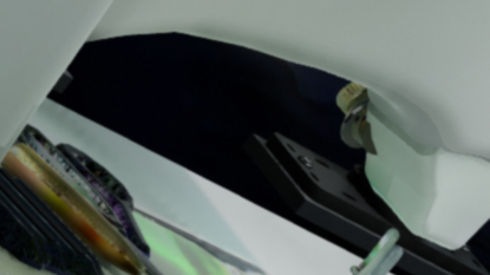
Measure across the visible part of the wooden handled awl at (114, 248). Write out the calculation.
True size ~ 1.5 cm
Endpoints: (104, 259), (124, 238)
Size in pixels = sqrt((124 - 104)**2 + (259 - 238)**2) = 29 px
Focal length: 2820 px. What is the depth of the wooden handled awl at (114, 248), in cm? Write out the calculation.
Depth = focal length * true size / size in pixels = 2820 * 1.5 / 29 = 145.9 cm
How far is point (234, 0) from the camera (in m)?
1.343
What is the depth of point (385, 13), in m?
1.389
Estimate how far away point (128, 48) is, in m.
2.203
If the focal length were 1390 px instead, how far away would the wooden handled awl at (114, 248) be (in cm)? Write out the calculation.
Depth = focal length * true size / size in pixels = 1390 * 1.5 / 29 = 71.9 cm
